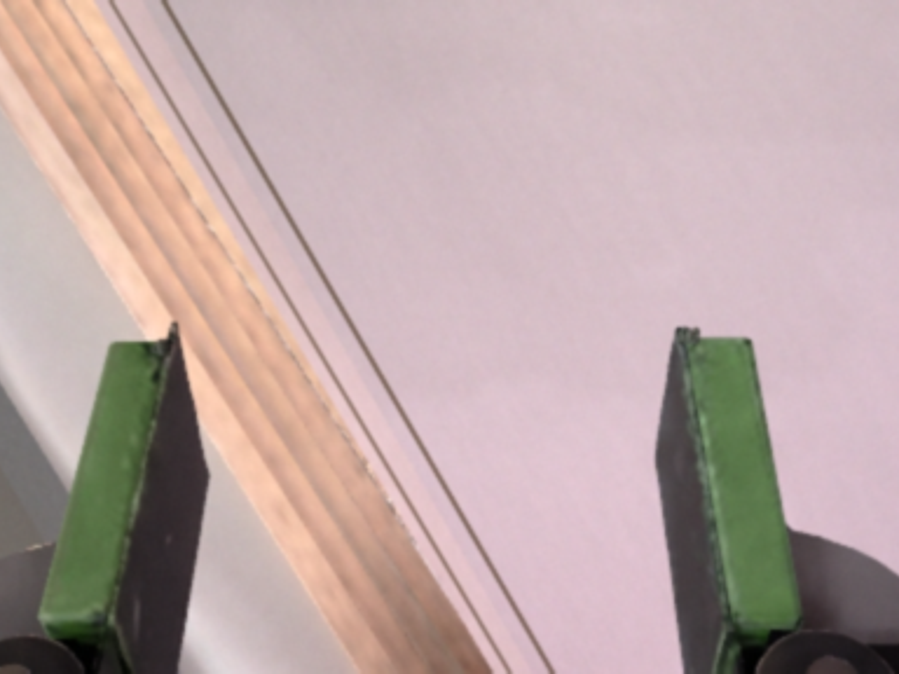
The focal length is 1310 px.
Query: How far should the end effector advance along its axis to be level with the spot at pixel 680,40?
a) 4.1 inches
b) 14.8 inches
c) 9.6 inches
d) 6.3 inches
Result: a
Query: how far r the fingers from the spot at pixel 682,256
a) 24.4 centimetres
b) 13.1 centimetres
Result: b
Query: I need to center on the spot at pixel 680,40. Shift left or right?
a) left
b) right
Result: b
